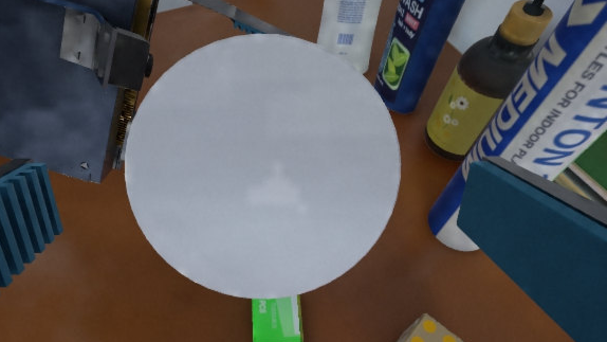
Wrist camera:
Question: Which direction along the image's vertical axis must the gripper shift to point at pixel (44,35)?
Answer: Up.

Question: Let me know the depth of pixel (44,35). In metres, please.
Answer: 0.200 m.

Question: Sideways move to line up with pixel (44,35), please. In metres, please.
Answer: Left by 0.112 m.

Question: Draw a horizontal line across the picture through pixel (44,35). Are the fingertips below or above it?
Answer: Below.

